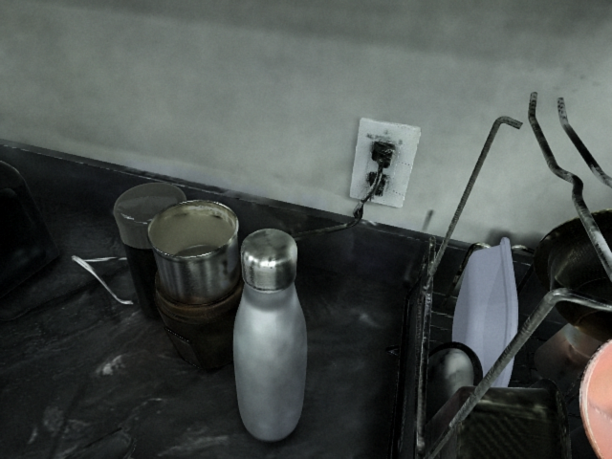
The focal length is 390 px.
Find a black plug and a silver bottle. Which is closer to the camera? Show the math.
Black plug: at (384, 160), depth ≈ 46.1 cm
Silver bottle: at (267, 353), depth ≈ 31.9 cm
Comparison: 31.9 < 46.1
Closer to the camera: silver bottle
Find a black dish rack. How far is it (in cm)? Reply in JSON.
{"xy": [436, 318], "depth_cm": 54.1}
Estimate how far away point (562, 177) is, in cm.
22.0
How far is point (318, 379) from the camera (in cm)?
48.7
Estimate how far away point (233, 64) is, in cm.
48.4
